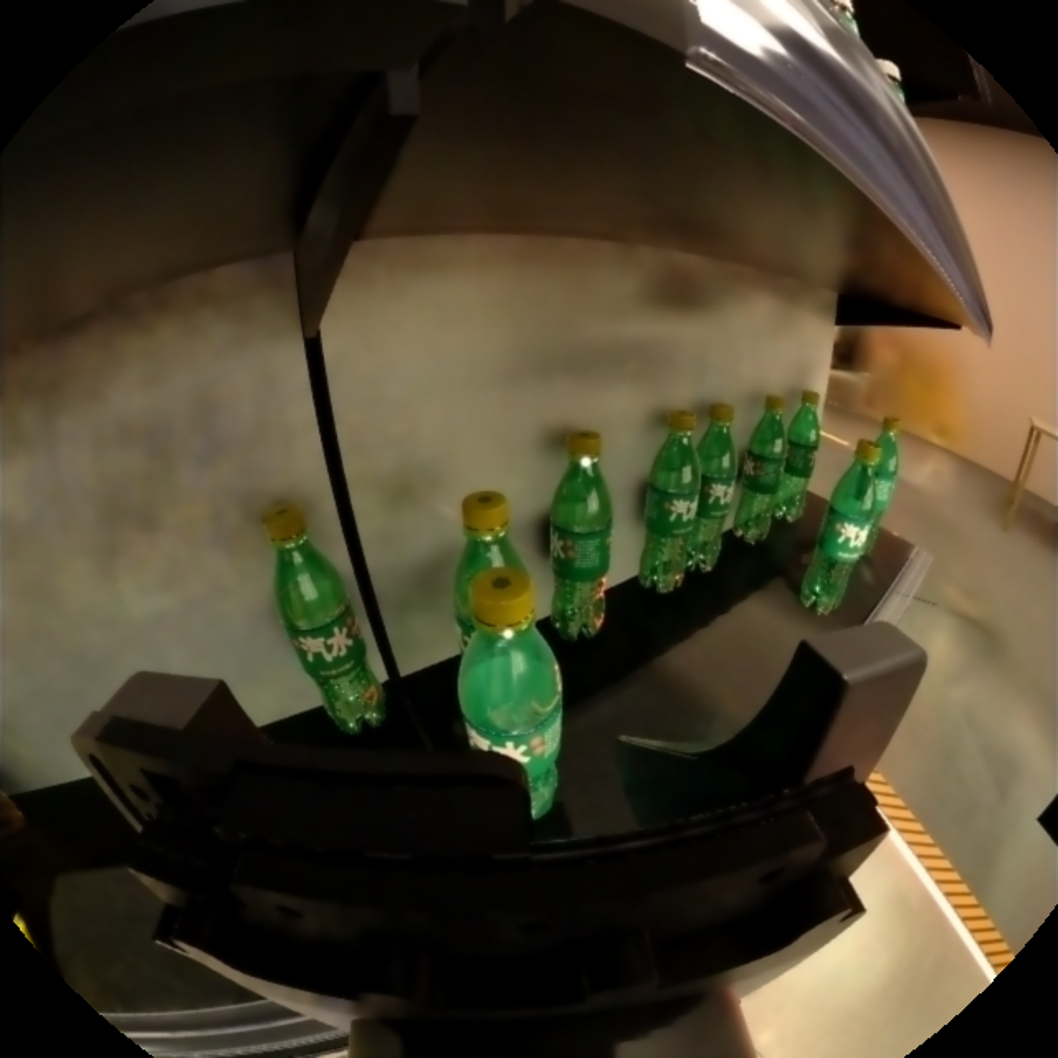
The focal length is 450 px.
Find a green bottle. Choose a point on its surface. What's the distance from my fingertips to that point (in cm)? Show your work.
Where the fingertips would meet: at (520, 756), depth ≈ 14.6 cm
Green bottle: at (511, 713), depth ≈ 22.0 cm
Forward = object depth − fingertip depth = 22.0 − 14.6 = 7.4 cm
Right of the fingertips ≈ -0.6 cm
Down from the fingertips ≈ 1.5 cm
Total distance = √(forward² + right² + down²) = √(7.4² + (-0.6)² + 1.5²) = 7.6 cm
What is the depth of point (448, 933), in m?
0.02
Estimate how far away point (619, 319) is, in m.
0.40
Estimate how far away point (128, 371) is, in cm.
20.2
